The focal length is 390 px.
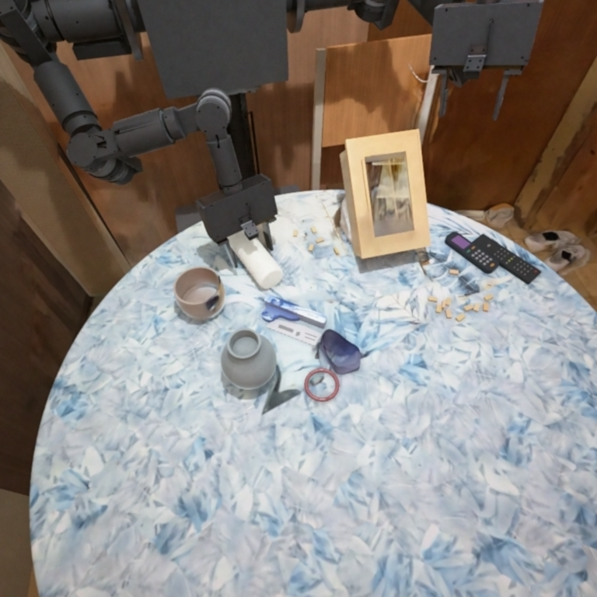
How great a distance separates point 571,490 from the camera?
2.113ft

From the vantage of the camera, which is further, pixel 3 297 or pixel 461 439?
pixel 3 297

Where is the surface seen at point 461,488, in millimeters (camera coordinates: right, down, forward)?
(271, 317, 649)

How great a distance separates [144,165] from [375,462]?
1.38m

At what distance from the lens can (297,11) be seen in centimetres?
81.3

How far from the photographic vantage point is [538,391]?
74.1cm

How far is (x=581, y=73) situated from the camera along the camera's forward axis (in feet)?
4.88

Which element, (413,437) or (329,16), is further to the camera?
(329,16)

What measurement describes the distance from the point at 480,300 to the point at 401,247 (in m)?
0.21

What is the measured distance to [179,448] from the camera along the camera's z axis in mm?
695

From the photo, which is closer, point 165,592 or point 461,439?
point 165,592

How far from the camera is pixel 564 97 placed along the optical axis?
1563 mm

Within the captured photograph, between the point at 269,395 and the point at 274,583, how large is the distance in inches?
11.51

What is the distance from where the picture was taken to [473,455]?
0.68m

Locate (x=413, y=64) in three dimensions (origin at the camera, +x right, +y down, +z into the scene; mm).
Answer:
(388, -794, 1319)

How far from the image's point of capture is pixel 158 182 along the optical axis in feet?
5.26

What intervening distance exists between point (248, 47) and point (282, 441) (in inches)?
32.02
